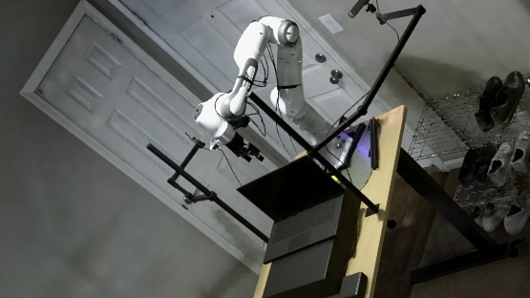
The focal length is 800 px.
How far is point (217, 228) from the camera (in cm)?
506.6
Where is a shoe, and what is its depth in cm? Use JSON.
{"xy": [507, 101], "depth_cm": 378.7}
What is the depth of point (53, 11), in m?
4.505
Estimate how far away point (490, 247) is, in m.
4.012
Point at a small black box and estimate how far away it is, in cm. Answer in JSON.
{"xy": [353, 291], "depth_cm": 292.1}
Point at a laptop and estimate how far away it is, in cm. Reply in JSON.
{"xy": [293, 207], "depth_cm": 337.7}
